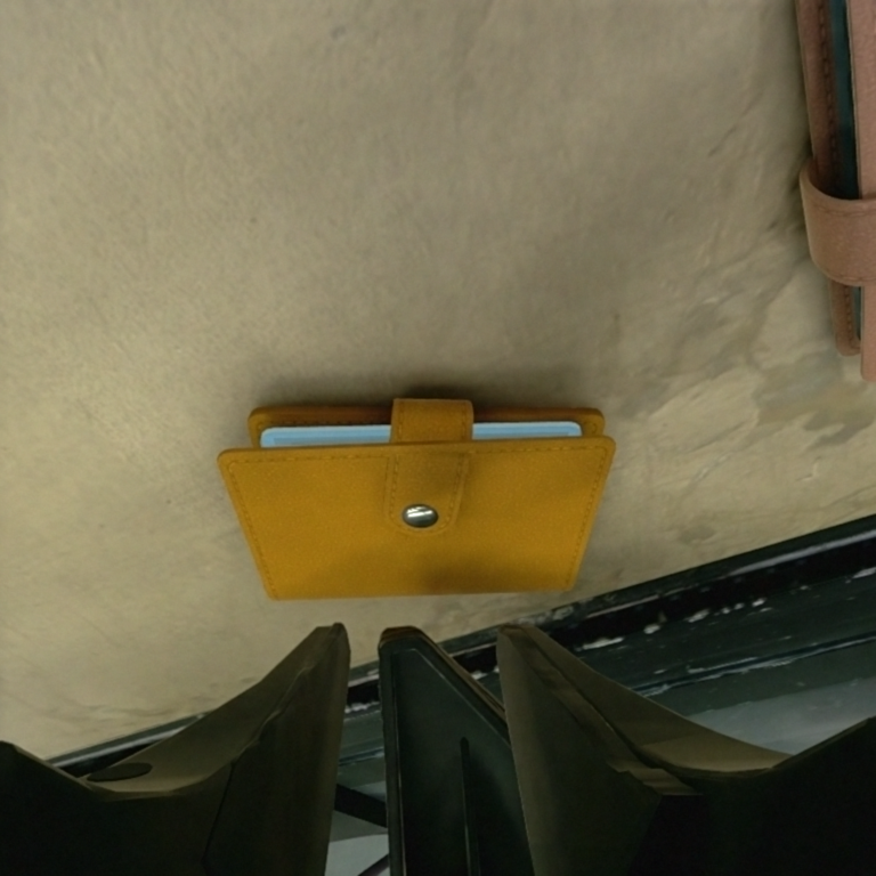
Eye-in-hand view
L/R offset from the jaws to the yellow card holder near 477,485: 1.6 cm to the right.
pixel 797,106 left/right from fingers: 7.8 cm to the right.
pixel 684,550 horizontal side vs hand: Right.
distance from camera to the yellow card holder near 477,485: 17.2 cm.
